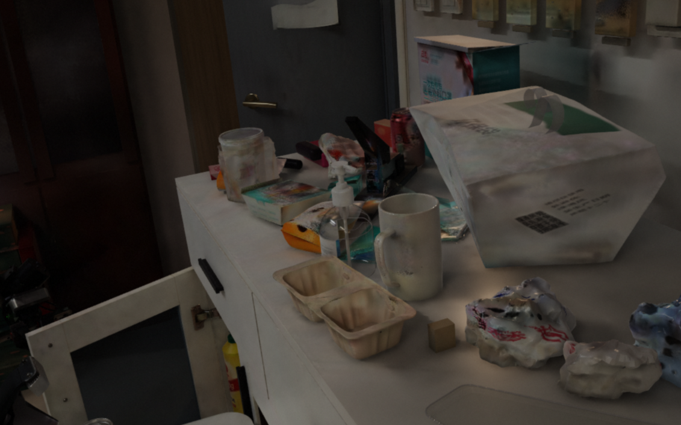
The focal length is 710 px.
Q1. Would you say the beige two-compartment tray at (x=338, y=299) sits under 50 centimeters away from the camera? Answer yes or no.
A1. no

Q2. What's the depth to the crumpled white bag at (x=504, y=338)?
A2. 73.3 centimeters

Q3. How far into the scene is the white mug at (x=398, y=255), counting from the camera?
A3. 90.0 centimeters

